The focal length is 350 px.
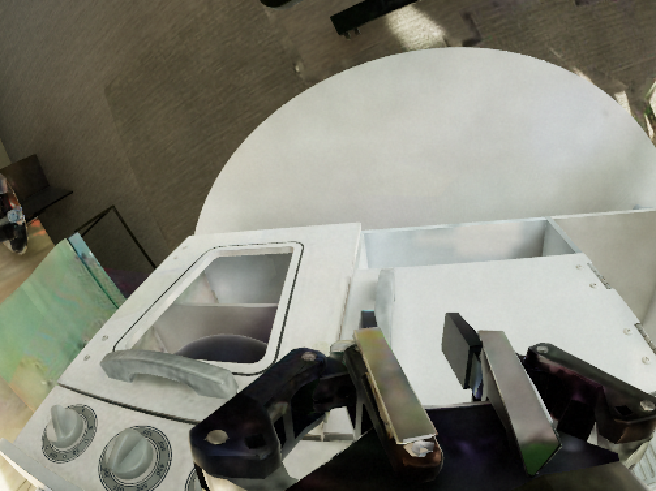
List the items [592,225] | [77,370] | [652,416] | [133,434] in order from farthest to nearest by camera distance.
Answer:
[592,225] > [77,370] > [133,434] > [652,416]

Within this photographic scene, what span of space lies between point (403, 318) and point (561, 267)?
6.46 inches

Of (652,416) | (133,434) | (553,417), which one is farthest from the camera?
(133,434)

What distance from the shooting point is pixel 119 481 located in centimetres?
16.0

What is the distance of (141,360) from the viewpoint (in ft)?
0.72

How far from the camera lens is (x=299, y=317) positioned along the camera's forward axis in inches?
11.36

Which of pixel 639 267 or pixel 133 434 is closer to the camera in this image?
pixel 133 434

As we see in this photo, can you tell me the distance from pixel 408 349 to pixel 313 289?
4.54 inches

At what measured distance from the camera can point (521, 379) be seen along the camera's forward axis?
0.269 ft

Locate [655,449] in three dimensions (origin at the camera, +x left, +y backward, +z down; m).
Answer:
(-0.173, -0.107, 0.117)

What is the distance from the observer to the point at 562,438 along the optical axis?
0.07m

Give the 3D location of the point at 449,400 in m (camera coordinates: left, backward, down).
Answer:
(-0.071, -0.189, 0.095)

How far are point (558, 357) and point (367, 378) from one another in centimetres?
7.2

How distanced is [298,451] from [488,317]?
169mm

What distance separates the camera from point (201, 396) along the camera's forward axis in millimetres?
222

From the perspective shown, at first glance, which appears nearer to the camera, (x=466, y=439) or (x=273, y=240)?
(x=466, y=439)

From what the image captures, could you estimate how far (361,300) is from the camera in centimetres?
29.7

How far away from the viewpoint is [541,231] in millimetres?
391

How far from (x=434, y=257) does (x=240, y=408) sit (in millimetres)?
384

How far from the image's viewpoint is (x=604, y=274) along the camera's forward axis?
40.3 centimetres

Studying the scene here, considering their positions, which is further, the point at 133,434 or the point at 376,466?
the point at 133,434

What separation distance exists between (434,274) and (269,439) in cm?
26.4

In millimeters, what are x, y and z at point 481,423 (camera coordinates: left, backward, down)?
(-40, -80, 49)
